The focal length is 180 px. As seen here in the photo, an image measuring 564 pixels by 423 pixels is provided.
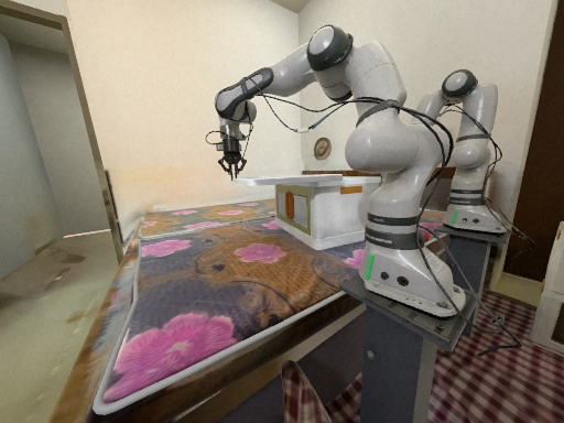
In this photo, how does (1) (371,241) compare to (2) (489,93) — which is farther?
(2) (489,93)

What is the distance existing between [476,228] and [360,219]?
0.529m

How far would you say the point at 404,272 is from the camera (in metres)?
0.413

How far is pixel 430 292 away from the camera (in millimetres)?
385

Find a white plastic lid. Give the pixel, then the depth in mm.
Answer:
(256,183), 564 mm

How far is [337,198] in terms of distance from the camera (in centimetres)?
77.3

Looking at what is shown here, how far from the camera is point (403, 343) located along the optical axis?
441 mm

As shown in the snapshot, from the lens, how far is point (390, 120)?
0.385 metres

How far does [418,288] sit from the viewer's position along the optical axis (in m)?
0.399

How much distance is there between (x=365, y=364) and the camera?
1.782ft

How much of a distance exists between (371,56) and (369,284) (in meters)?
0.556

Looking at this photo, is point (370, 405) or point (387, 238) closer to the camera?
point (387, 238)

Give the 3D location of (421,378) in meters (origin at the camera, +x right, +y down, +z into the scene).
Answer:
(0.335, 0.401, 0.443)

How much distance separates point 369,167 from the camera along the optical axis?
15.84 inches

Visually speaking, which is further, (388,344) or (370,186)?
(370,186)

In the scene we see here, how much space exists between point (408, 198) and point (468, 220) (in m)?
0.761

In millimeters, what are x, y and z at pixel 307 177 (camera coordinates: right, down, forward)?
(88, -115, 629)

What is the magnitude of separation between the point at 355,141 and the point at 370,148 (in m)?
0.037
